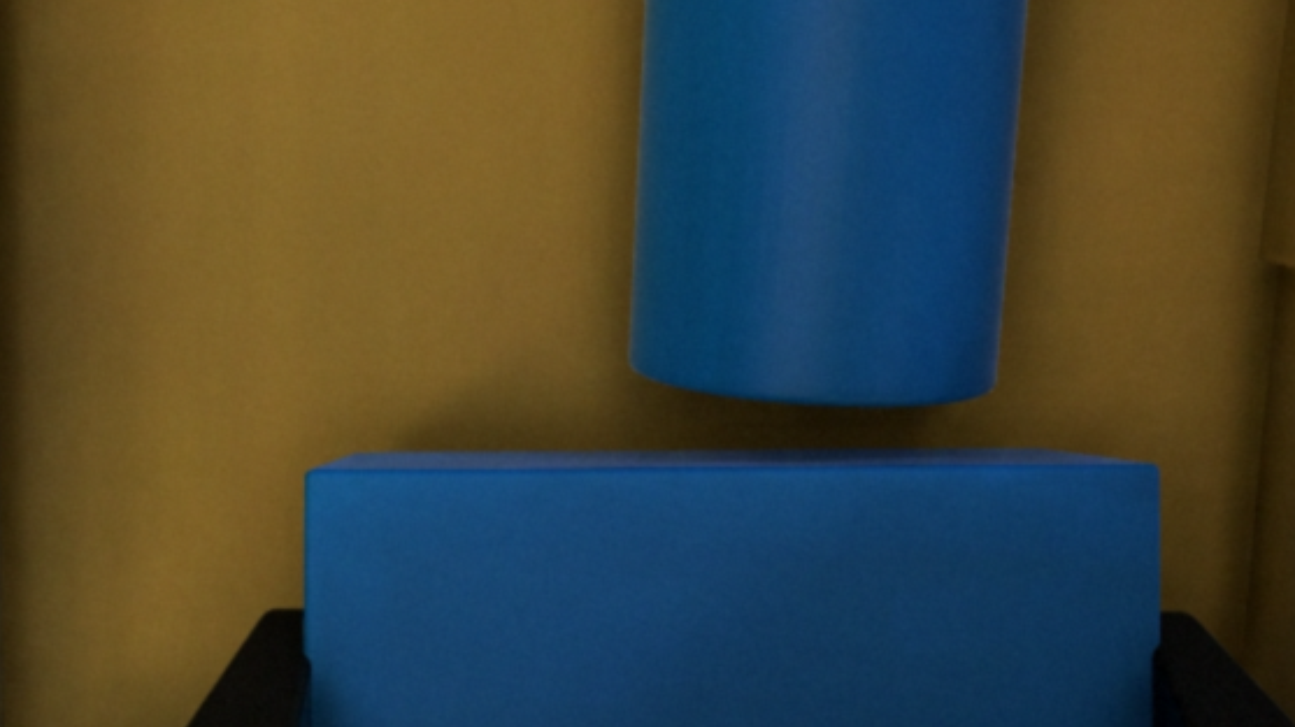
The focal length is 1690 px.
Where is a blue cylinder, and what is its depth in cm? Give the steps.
Pixel: (814, 117)
Opposite edges: (639, 137), (1015, 154)
Size in pixels = sqrt((1015 - 639)^2 + (154 - 137)^2) = 376 px
True size ≈ 2.8 cm
Depth = focal length * true size / size in pixels = 1690 * 2.8 / 376 = 12.6 cm
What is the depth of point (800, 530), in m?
0.12
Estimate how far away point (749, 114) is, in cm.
12.2
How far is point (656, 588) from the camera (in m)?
0.12
